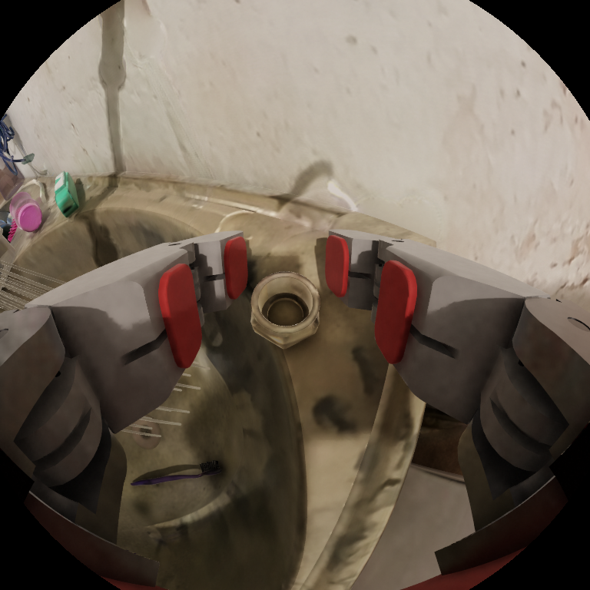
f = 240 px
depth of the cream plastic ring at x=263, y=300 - 14.4 cm
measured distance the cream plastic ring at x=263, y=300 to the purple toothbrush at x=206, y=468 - 27.3 cm
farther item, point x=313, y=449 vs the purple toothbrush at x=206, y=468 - the purple toothbrush at x=206, y=468
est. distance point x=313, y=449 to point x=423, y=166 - 18.6 cm
